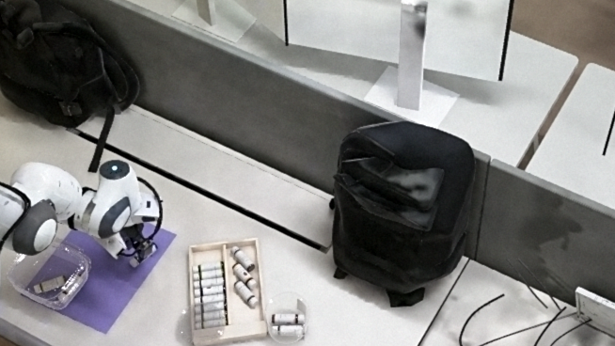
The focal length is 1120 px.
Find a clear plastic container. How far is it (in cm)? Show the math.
Location: (39, 284)
Opposite edges: (30, 298), (68, 241)
Size in pixels = sqrt((68 - 30)^2 + (298 - 241)^2) = 69 px
Actual size ≈ 17.3 cm
Distance = focal length * actual size / size in pixels = 1120 * 17.3 / 69 = 280.8 cm
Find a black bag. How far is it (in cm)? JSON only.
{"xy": [51, 55], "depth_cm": 298.7}
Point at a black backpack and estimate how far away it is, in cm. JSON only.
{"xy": [386, 196], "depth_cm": 262.3}
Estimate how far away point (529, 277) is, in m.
2.893
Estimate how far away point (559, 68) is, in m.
3.386
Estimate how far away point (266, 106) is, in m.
2.937
